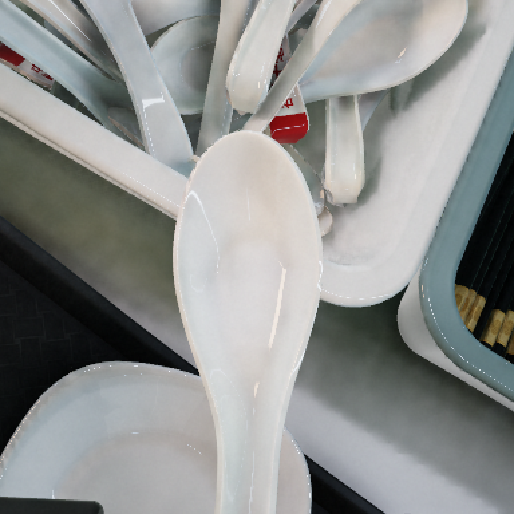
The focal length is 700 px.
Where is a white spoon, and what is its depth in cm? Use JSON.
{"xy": [240, 284], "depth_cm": 19.4}
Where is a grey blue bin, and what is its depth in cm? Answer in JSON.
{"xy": [446, 348], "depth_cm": 25.5}
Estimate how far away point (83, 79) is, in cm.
29.9
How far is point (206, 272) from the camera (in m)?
0.19
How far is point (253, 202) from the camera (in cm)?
19.4
